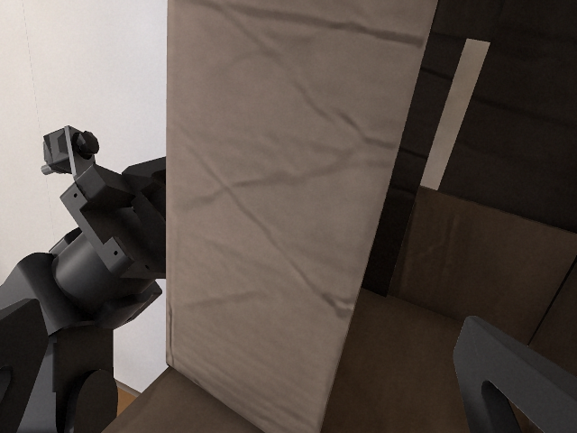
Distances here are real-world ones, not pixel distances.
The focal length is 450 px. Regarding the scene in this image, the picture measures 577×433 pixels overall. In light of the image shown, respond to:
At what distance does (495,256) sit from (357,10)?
9.11 inches

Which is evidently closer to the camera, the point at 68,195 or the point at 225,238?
the point at 225,238

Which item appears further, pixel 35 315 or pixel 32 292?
pixel 32 292

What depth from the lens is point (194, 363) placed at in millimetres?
269

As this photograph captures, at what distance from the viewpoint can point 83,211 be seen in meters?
0.264

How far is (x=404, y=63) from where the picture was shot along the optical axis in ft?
0.544

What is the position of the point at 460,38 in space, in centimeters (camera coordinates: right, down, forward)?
(10.9, -11.3, 28.5)

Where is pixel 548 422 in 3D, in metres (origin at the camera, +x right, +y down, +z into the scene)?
(0.045, 0.036, 0.078)

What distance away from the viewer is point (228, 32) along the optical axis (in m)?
0.182

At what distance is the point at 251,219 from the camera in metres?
0.211

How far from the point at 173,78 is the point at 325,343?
0.138 metres

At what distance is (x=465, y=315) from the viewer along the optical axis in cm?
36.0

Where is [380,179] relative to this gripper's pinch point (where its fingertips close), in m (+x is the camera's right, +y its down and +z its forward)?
(0.044, -0.042, 0.072)

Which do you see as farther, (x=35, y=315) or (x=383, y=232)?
(x=383, y=232)

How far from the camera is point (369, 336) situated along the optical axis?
337mm

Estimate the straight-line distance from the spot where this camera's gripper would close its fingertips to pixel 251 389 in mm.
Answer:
153

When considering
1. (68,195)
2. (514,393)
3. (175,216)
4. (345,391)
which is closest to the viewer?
(514,393)

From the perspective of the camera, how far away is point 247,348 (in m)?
0.237

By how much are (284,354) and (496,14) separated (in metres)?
0.234

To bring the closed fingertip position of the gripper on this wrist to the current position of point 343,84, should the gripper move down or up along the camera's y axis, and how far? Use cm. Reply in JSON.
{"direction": "up", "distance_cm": 7.8}

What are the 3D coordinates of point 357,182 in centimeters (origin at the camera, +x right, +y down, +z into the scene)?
(2.8, -1.4, 18.5)

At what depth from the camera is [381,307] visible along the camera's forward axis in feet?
1.208

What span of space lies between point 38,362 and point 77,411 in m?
0.205

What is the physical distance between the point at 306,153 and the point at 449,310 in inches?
9.34

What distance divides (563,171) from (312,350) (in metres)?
0.205

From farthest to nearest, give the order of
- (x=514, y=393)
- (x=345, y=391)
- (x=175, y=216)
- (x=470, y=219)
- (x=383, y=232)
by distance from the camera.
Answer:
(x=383, y=232), (x=470, y=219), (x=345, y=391), (x=175, y=216), (x=514, y=393)

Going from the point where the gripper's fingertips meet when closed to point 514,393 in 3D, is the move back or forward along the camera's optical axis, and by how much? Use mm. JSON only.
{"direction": "back", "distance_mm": 21}
